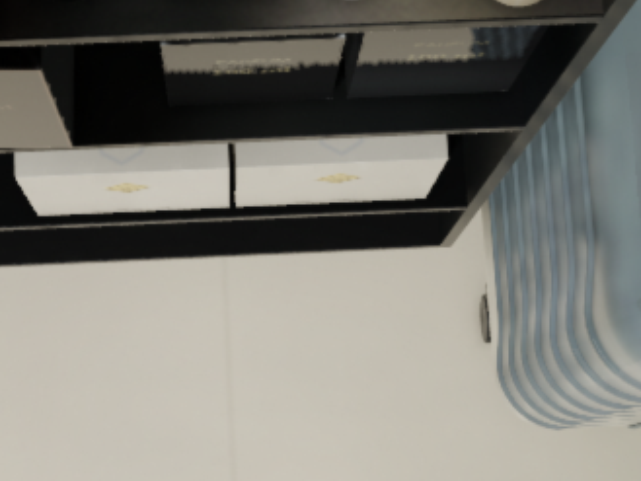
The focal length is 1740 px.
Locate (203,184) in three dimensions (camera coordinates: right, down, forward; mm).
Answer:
(-91, -44, 1357)

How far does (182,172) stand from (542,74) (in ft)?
1.05

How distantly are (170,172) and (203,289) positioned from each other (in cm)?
43.1

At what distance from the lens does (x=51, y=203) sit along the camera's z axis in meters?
1.40

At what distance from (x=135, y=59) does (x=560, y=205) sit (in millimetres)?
326

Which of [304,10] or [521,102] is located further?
[521,102]

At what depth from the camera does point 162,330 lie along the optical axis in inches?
67.56

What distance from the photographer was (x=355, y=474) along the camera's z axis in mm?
1702

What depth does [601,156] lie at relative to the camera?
1.14 meters

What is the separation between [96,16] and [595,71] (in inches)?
15.00

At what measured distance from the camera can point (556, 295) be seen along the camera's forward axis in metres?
1.30

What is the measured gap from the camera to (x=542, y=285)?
135.4 cm

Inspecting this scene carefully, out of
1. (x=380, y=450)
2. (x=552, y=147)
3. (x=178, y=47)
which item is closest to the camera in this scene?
(x=178, y=47)

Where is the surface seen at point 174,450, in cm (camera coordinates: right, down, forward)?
(-14.2, 20.4, 169.7)

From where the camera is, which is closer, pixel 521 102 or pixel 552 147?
pixel 521 102

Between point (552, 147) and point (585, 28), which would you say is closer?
point (585, 28)

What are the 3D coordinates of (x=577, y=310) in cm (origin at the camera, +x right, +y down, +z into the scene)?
(18.0, 4.9, 122.5)

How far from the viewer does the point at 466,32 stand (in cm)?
103.1

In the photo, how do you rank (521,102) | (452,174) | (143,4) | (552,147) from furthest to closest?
(452,174), (552,147), (521,102), (143,4)

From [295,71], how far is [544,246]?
322mm

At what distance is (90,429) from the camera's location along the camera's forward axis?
169.7 centimetres

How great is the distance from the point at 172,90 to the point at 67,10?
220 millimetres

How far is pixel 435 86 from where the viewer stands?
3.797 ft
